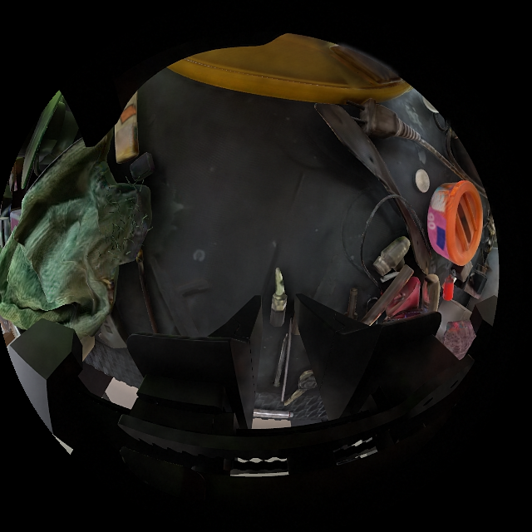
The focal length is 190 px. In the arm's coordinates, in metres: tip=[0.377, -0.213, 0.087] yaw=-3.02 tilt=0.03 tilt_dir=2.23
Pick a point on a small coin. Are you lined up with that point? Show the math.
Small coin: pixel (421, 180)
Where the gripper would land: (275, 290)
Error right in the image ≈ 0.116 m
Error up in the image ≈ 0.086 m
Image right, in the arm's axes = (cos(yaw), sin(yaw)) = (cos(-3.02), sin(-3.02)) = (-0.993, -0.121)
Image up, in the arm's axes = (-sin(yaw), cos(yaw)) = (0.121, -0.993)
Move = error right × image right + error up × image up = 0.116 × (-0.993, -0.121) + 0.086 × (0.121, -0.993) = (-0.105, -0.099) m
Target = tip + move = (0.377, -0.213) + (-0.105, -0.099) = (0.272, -0.312) m
Distance to move = √((-0.105)² + (-0.099)²) = 0.144 m
Lined up (within 0.02 m)? 0.144 ≥ 0.02, so no
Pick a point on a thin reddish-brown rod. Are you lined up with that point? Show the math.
Thin reddish-brown rod: pixel (155, 331)
Where the gripper would land: (275, 290)
Error right in the image ≈ -0.097 m
Error up in the image ≈ -0.034 m
Image right, in the arm's axes = (cos(yaw), sin(yaw)) = (cos(-3.02), sin(-3.02)) = (-0.993, -0.121)
Image up, in the arm's axes = (-sin(yaw), cos(yaw)) = (0.121, -0.993)
Move = error right × image right + error up × image up = -0.097 × (-0.993, -0.121) + (-0.034) × (0.121, -0.993) = (0.092, 0.045) m
Target = tip + move = (0.377, -0.213) + (0.092, 0.045) = (0.469, -0.168) m
Distance to move = √(0.092² + 0.045²) = 0.102 m
Lined up (within 0.02 m)? 0.102 ≥ 0.02, so no
